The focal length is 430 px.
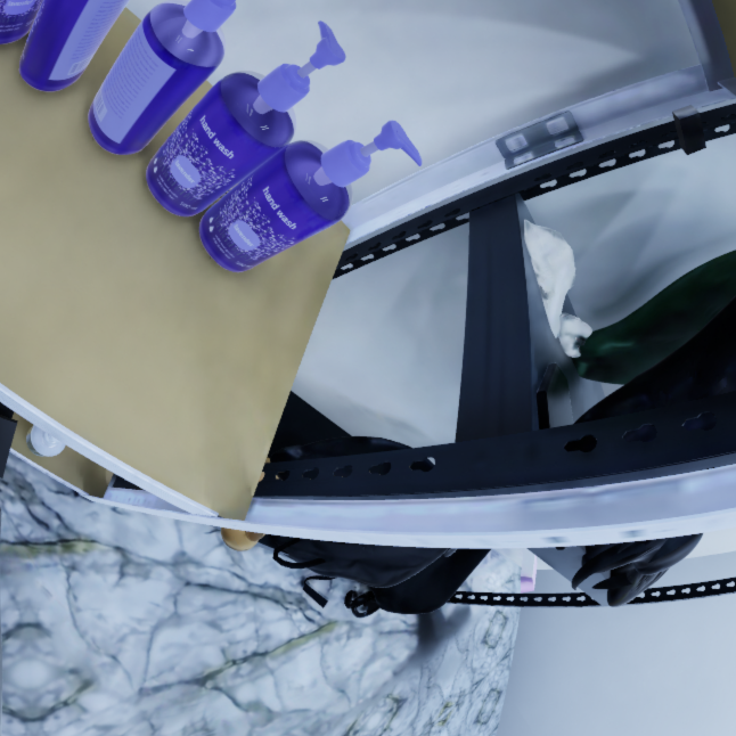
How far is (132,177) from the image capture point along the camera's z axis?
1.012 feet

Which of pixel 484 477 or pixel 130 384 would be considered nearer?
pixel 484 477

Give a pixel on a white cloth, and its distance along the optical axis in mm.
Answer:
(541, 246), 378 mm

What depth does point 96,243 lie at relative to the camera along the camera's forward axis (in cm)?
27.6

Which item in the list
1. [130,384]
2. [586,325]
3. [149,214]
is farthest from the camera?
[586,325]

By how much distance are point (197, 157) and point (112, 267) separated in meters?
0.11

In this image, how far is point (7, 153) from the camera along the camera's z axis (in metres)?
0.21

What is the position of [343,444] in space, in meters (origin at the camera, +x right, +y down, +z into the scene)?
(-0.043, 0.136, 0.747)

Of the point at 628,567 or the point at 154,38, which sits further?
the point at 628,567

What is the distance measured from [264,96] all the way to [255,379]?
242 mm

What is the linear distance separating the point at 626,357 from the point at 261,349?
0.39 metres

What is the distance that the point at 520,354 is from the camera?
0.30m

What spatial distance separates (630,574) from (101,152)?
0.84 metres

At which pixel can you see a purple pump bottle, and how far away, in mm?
(229, 140), 261 mm

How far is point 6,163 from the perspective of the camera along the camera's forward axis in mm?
215

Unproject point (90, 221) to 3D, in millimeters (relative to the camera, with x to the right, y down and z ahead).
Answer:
(-216, -117, 274)

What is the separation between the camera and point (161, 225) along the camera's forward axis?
32.7 centimetres

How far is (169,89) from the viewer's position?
0.781 feet

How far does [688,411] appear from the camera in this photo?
197 mm
